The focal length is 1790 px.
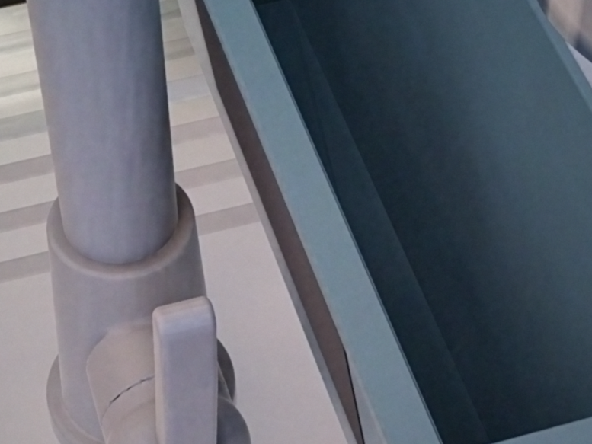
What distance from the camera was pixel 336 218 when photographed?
0.283 m

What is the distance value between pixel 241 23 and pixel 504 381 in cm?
11.4

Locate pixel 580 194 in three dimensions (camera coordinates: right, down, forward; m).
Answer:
(0.050, -0.005, 0.313)

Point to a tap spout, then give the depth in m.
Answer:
(104, 135), 0.378 m

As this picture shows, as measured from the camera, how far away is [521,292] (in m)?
0.359

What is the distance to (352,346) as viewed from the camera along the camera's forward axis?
0.877 feet

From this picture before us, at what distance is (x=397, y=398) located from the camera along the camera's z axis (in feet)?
0.856

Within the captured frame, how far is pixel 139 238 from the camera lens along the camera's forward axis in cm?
40.6

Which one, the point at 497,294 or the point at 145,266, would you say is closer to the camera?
the point at 497,294

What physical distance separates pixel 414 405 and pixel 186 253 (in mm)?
164

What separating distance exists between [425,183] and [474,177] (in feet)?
0.127

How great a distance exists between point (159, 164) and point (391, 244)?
0.250 feet

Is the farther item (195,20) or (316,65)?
(316,65)

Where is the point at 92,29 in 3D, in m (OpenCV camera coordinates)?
(-0.040, -0.038, 0.355)

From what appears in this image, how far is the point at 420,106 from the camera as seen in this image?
0.398 m

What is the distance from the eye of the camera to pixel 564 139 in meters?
0.314

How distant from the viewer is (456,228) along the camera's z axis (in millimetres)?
393

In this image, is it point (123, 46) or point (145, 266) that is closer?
point (123, 46)
